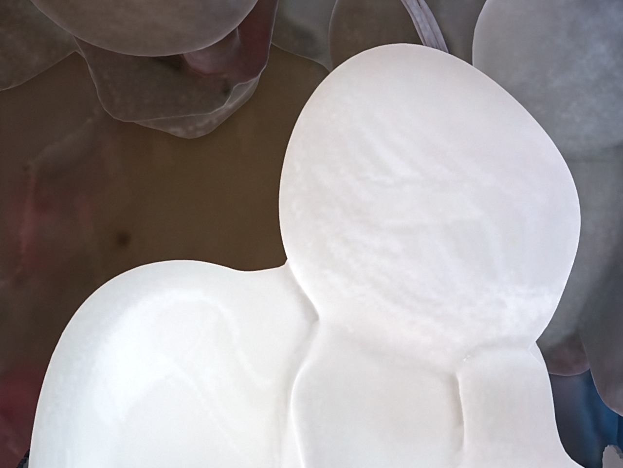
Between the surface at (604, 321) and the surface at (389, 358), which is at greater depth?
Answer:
The surface at (604, 321)
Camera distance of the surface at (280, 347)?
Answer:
0.107 meters
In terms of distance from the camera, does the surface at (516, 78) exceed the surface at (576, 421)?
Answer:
No
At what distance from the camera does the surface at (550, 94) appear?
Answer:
0.129 meters
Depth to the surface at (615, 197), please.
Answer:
0.143 meters
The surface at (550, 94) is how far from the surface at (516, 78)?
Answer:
0.007 meters
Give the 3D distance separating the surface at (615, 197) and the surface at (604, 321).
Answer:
0.030 meters
